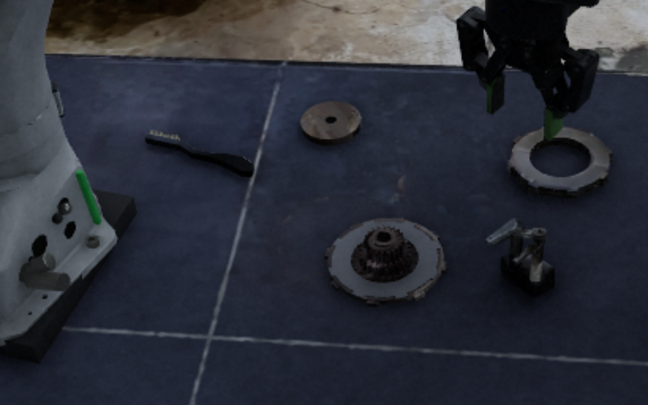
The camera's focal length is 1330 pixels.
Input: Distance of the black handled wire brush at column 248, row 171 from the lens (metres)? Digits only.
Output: 1.36
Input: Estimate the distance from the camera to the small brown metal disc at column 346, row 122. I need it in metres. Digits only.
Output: 1.40
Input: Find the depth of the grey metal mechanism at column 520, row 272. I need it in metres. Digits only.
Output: 1.20
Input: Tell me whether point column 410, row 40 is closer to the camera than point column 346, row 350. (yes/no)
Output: No
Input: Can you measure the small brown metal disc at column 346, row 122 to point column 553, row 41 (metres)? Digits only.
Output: 0.29
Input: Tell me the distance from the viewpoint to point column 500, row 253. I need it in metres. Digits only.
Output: 1.26
